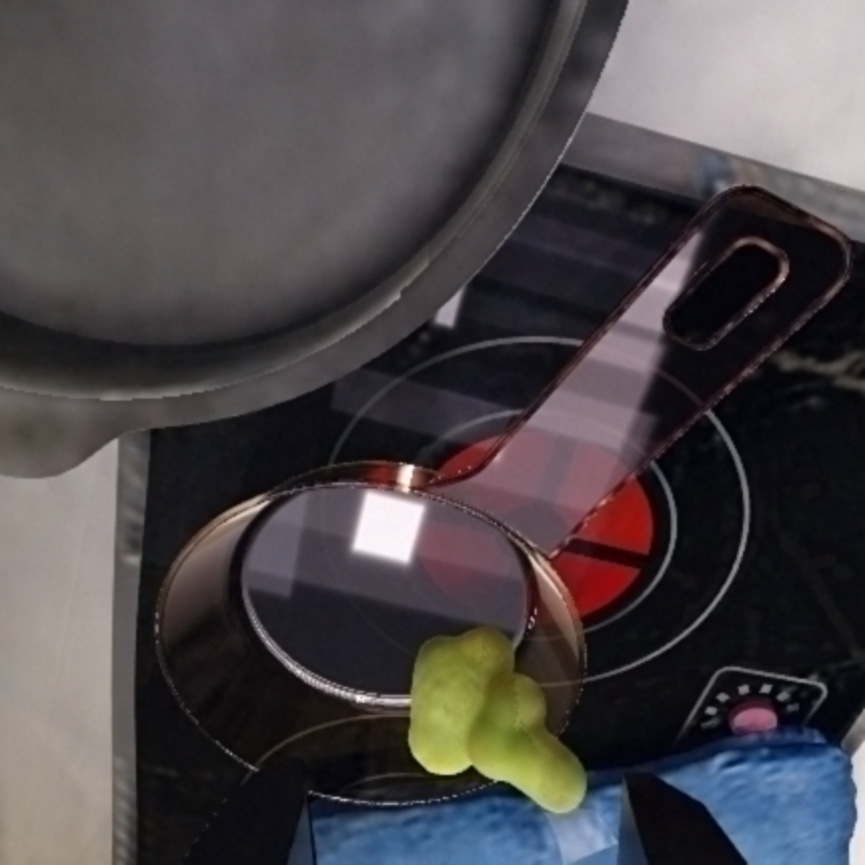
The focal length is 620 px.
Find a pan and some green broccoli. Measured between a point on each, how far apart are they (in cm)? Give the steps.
Pan: at (247, 655), depth ≈ 14.9 cm
Green broccoli: at (457, 697), depth ≈ 13.1 cm
Difference in the image plane ≈ 5.1 cm
Depth difference = 14.9 - 13.1 = 1.8 cm
Distance = √(difference in the image plane² + depth difference²) = √(5.1² + 1.8²) = 5.4 cm
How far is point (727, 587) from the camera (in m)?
0.144
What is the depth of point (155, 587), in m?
0.149
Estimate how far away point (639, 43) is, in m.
0.102
